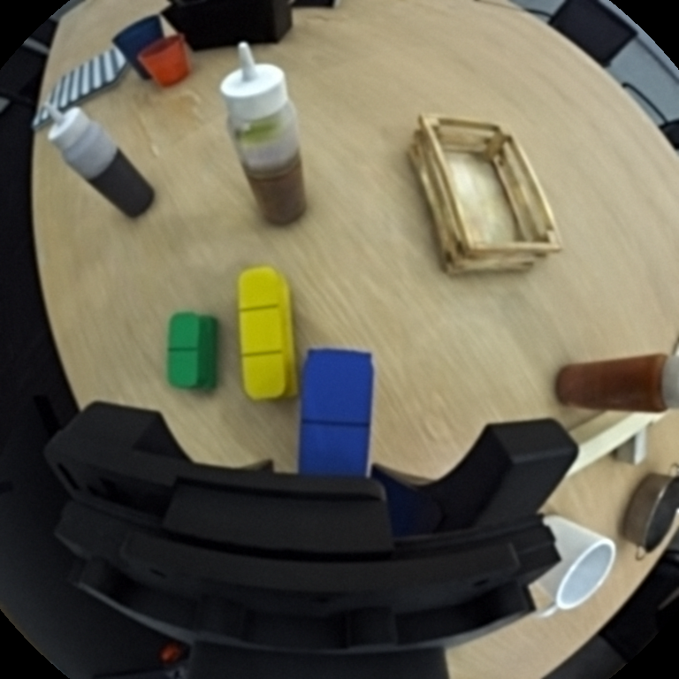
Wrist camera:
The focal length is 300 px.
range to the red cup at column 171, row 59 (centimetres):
26
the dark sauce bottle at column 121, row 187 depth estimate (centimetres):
22
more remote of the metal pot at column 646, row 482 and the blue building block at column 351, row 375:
metal pot
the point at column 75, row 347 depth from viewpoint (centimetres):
25
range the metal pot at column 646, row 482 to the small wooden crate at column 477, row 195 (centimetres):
47
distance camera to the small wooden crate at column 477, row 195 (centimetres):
28
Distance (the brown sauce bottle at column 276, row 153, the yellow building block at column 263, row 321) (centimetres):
12
